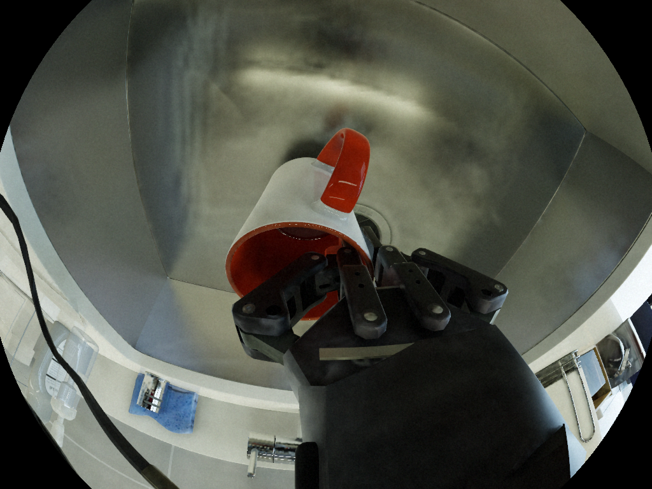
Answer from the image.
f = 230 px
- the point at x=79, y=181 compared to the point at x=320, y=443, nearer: The point at x=320, y=443.
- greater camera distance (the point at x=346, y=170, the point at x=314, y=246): The point at x=314, y=246.
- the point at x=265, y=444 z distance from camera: 21.3 cm.
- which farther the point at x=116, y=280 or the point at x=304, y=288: The point at x=116, y=280.
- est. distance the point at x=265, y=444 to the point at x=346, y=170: 32.1 cm.
